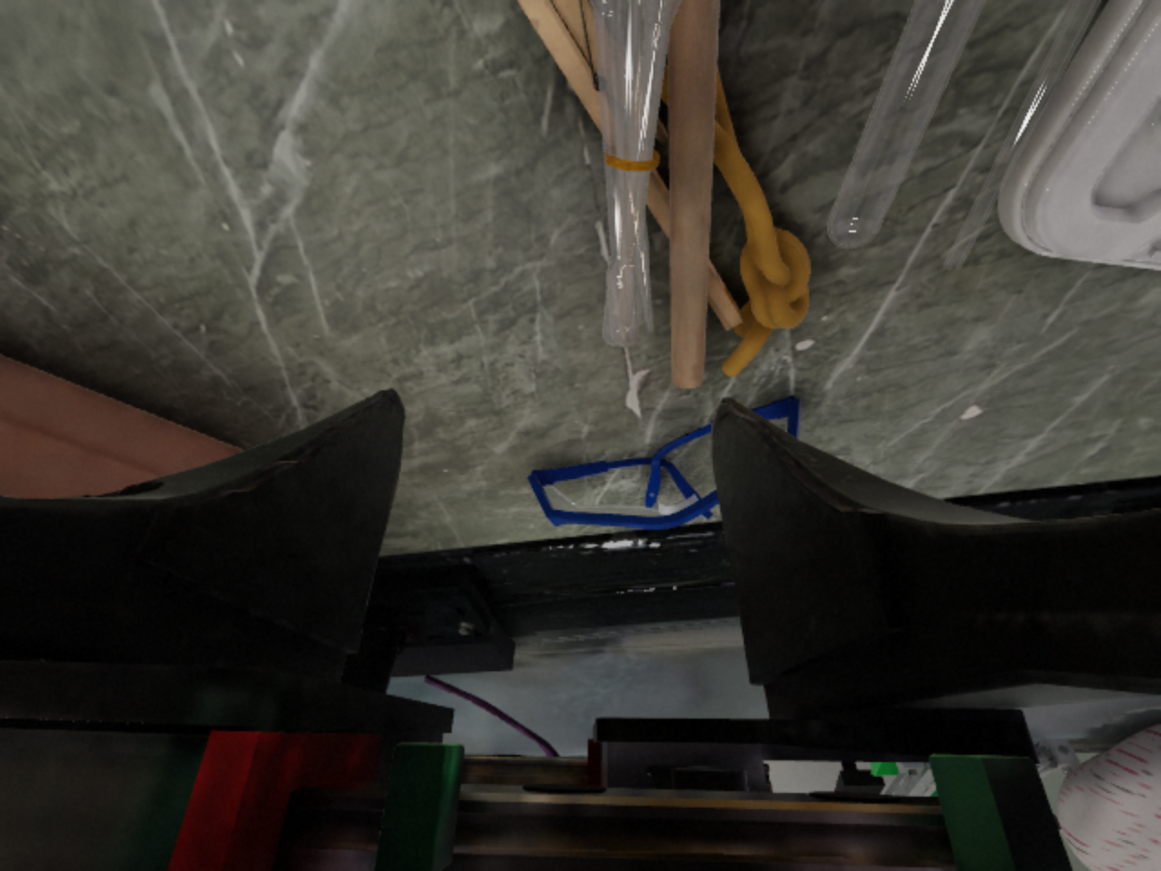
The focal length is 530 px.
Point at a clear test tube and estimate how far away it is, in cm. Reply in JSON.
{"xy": [935, 26], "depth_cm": 15.6}
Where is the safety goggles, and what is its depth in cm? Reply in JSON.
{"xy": [615, 518], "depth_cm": 26.8}
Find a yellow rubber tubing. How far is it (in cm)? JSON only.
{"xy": [768, 265], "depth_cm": 20.2}
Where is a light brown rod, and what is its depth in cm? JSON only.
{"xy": [690, 289], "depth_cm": 20.6}
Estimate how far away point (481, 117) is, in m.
0.192
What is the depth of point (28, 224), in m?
0.227
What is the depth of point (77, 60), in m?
0.185
